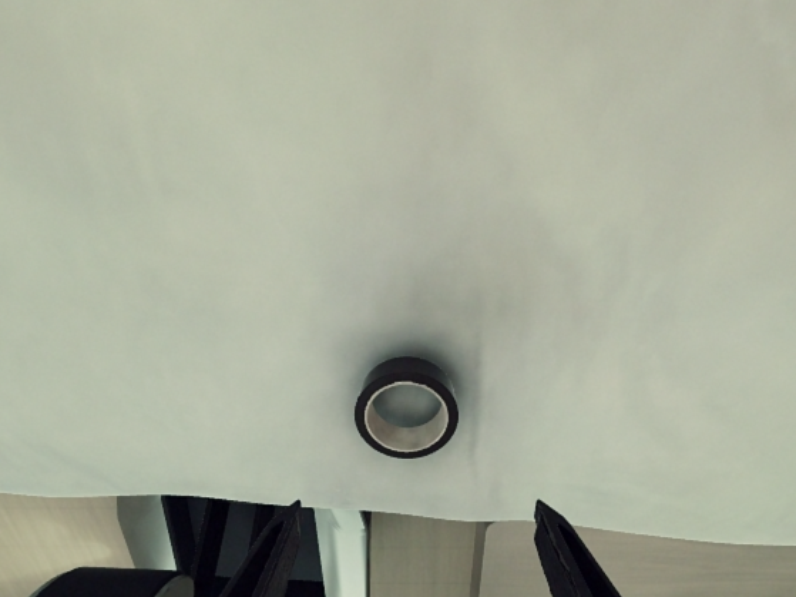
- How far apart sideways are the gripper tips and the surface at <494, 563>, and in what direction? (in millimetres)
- right by 81 millimetres
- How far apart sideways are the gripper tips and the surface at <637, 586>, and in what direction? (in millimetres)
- right by 234 millimetres
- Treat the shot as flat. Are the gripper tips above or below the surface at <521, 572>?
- above
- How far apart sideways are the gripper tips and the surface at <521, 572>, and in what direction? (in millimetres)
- right by 110 millimetres
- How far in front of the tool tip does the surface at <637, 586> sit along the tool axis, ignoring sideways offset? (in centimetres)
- 11.7 centimetres
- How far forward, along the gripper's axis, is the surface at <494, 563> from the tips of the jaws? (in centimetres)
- 11.8 centimetres
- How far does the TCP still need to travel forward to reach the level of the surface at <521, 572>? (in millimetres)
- 118 millimetres
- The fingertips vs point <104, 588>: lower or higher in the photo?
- higher
